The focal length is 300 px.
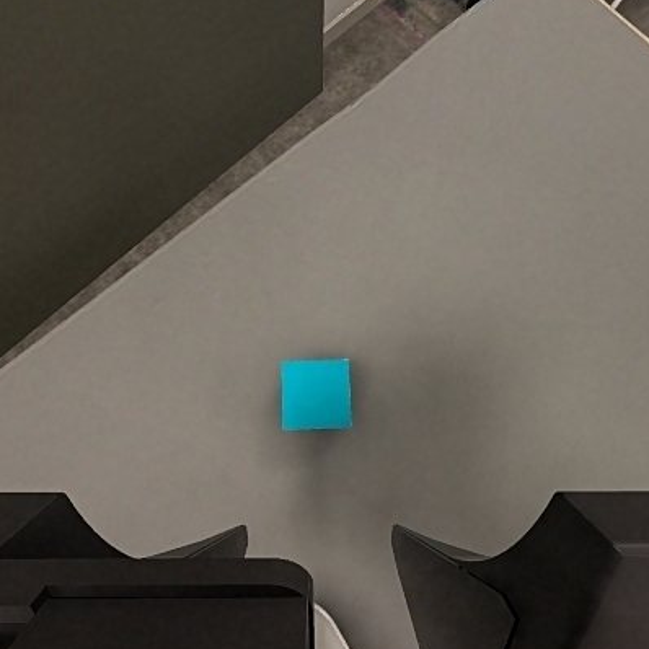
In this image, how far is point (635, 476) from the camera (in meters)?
0.20

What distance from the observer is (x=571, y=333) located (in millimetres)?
226

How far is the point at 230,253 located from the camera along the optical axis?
23.6cm

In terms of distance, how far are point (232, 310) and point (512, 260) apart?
22.0cm

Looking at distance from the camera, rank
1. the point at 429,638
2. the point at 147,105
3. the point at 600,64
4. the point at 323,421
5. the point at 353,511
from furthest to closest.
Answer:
1. the point at 147,105
2. the point at 600,64
3. the point at 353,511
4. the point at 323,421
5. the point at 429,638

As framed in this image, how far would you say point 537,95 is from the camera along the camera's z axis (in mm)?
281

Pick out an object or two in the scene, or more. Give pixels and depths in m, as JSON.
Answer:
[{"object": "blue cube", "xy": [315, 400], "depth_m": 0.169}]

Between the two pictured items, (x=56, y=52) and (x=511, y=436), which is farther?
(x=56, y=52)

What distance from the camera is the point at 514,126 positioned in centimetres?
27.3

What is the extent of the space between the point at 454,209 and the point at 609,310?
0.465 feet

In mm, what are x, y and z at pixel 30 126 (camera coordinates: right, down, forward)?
(-614, -400, 677)

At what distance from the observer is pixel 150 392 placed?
0.679ft

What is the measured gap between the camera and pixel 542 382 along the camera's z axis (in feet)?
0.71

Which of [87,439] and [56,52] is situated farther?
[56,52]

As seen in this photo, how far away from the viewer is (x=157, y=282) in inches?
8.99

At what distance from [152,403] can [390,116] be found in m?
0.29

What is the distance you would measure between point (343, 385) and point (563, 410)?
0.556ft

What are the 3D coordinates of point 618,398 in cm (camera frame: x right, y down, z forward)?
(21.6, 5.7, 21.3)
